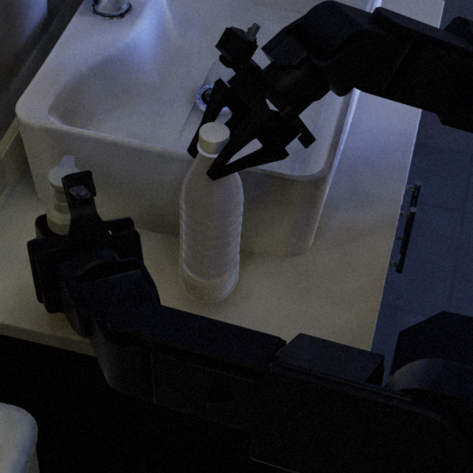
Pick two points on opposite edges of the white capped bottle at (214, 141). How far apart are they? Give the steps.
Physical span ≈ 3.3 cm
Opposite edges: (214, 121), (214, 153)
Span in the image = 153 - 121 = 32 px
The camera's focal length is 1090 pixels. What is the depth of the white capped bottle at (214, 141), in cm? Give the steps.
Distance = focal length × physical span / span in the image = 1090 × 3.3 / 32 = 112.4 cm
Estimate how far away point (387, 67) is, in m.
1.084
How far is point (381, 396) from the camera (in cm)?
81.3
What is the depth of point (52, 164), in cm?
125.2
